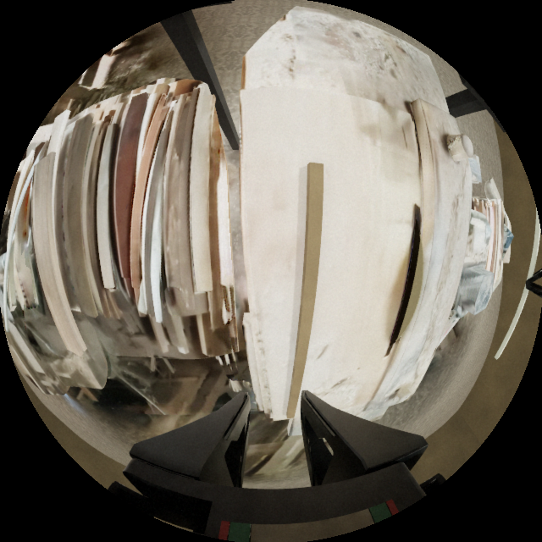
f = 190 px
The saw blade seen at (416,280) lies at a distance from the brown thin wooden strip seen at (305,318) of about 13 cm.
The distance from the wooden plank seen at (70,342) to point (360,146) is 48 cm.
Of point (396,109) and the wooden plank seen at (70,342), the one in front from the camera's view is point (396,109).
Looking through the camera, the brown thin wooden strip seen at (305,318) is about 16 cm away.
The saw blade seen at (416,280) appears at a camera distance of 16 cm.
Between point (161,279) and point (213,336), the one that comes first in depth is point (161,279).
